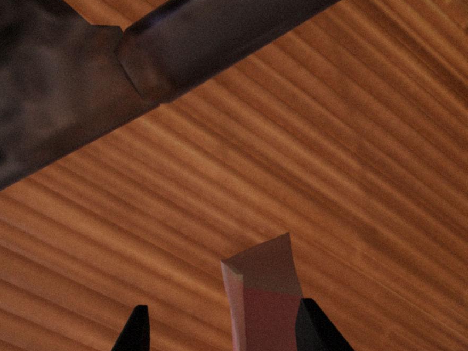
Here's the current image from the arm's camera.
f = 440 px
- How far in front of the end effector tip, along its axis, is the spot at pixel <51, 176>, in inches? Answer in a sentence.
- The spot at pixel <51, 176> lies ahead of the gripper tips, along the gripper axis, by 1.5 in.
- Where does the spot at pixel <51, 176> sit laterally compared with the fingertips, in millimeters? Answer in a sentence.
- In the left-right direction, the spot at pixel <51, 176> is displaced from the claw by 55 mm left.
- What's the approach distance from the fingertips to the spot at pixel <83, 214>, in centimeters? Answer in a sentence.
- To be level with the spot at pixel <83, 214>, the gripper must still advance 3.4 cm.
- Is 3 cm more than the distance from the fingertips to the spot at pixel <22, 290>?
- No.
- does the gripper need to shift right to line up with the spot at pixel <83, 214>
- No.
